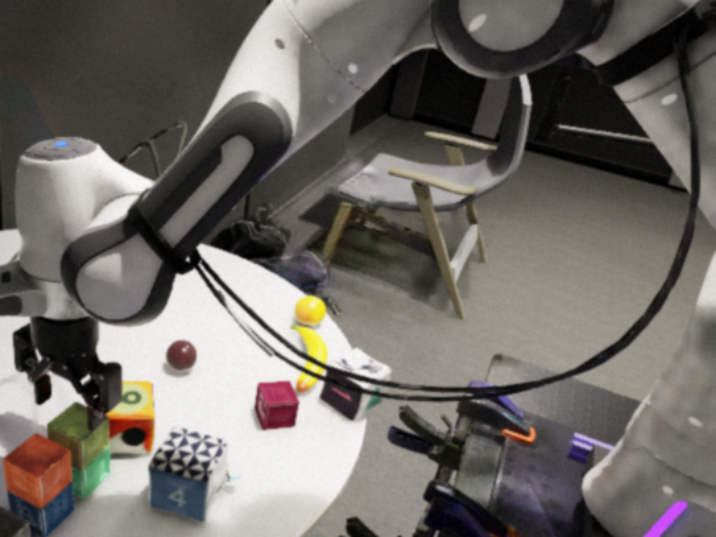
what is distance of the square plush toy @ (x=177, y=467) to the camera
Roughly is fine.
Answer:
About 81 cm.
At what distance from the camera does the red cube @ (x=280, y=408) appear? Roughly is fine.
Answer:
About 99 cm.
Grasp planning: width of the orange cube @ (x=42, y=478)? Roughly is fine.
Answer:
About 8 cm.
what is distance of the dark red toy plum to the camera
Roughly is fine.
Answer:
About 107 cm.
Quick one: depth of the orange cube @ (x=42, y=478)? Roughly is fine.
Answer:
About 75 cm.
